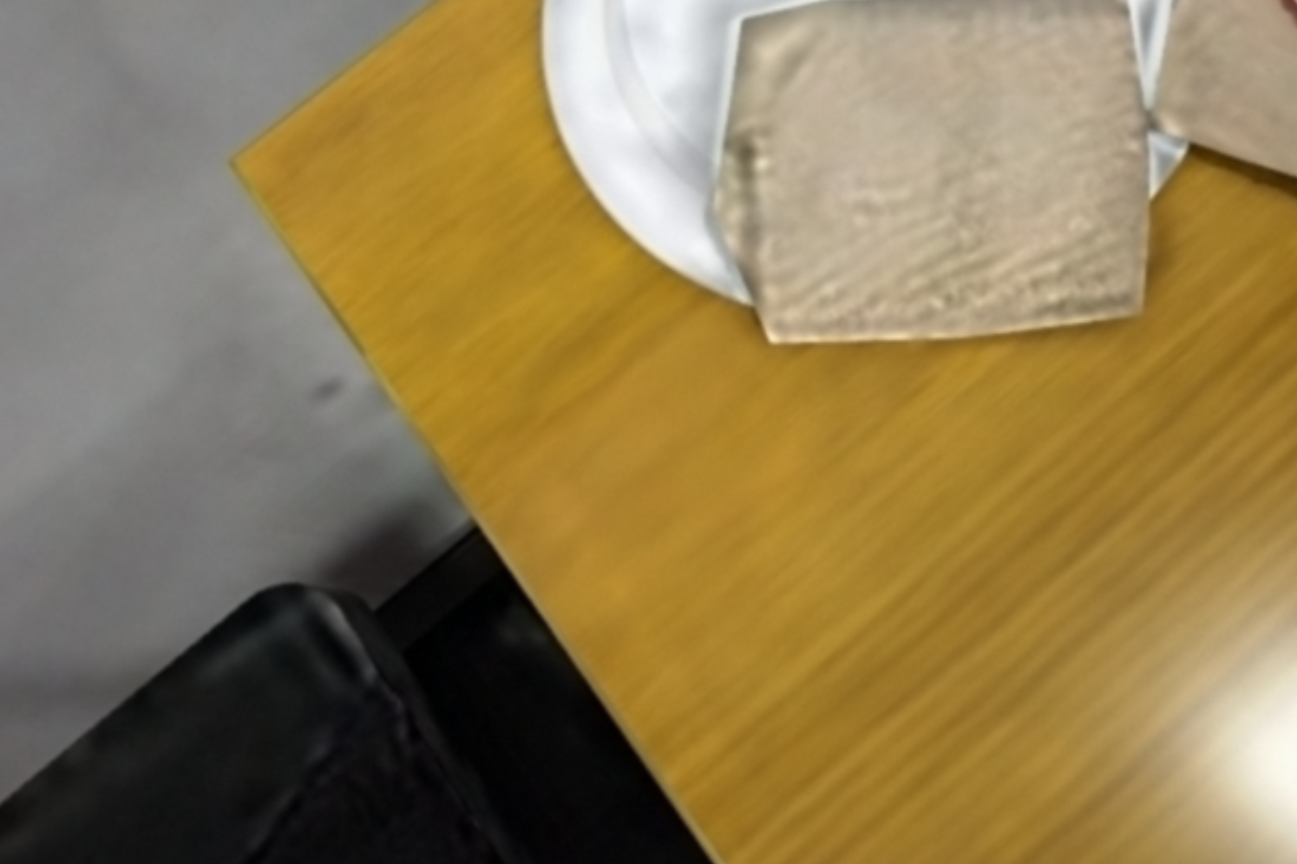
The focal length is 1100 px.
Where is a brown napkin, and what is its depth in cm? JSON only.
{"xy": [904, 159], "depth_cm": 27.5}
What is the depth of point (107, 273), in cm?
44.3
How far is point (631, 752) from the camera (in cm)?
101.0
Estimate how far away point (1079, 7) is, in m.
0.280
